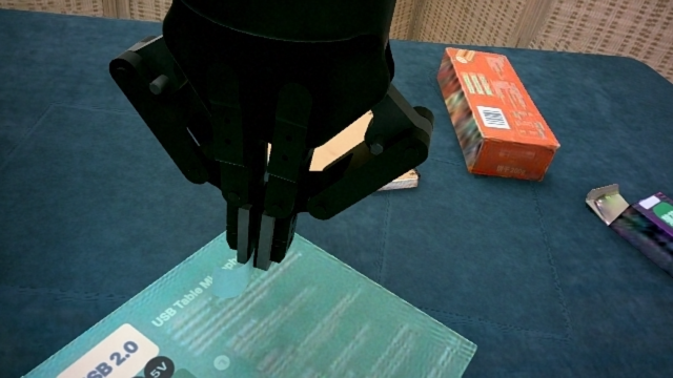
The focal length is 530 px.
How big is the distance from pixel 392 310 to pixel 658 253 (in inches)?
14.10

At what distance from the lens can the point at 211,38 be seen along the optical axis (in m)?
0.182

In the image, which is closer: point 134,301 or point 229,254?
point 134,301

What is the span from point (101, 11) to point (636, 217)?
129.6cm

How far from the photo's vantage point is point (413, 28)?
5.719ft

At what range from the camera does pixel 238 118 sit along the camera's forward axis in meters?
0.192

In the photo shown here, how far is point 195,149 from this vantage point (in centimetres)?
21.4

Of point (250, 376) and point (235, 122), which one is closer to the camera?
point (235, 122)

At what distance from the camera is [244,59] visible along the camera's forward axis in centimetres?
18.3

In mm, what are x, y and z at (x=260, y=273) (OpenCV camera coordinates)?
(-44, 49, 304)

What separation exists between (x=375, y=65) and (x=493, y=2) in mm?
1336

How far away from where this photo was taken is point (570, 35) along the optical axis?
1.255 metres

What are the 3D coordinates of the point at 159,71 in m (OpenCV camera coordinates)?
(-0.069, -0.045, 0.204)

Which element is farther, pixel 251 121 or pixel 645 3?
pixel 645 3

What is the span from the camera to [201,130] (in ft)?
0.758

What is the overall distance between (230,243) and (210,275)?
0.193ft

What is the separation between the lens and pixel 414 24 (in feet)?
5.691

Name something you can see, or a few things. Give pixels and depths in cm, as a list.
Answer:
- orange box (494, 108): 61.9 cm
